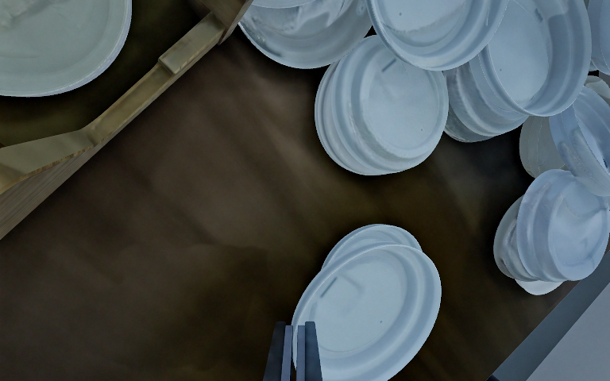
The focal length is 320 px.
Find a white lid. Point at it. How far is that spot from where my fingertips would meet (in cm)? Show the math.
Where the fingertips would meet: pixel (295, 341), depth: about 13.9 cm
White lid: pixel (379, 118), depth: about 17.4 cm
Ahead = object depth - fingertip depth = 17.4 - 13.9 = 3.5 cm
Right of the fingertips: about 4.4 cm
Down from the fingertips: about -10.4 cm
Straight-line distance = sqrt(ahead^2 + right^2 + down^2) = sqrt(3.5^2 + 4.4^2 + (-10.4)^2) = 11.8 cm
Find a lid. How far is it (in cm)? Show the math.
Pixel: (576, 218)
Edge pixels: (563, 169), (563, 281)
Size in pixels = 281 - 169 = 112 px
Physical size: about 8.3 cm
Distance from the camera = focal length * physical size / size in pixels = 320 * 8.3 / 112 = 23.7 cm
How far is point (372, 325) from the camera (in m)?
0.17
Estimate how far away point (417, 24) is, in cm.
16.4
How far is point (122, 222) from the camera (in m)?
0.17
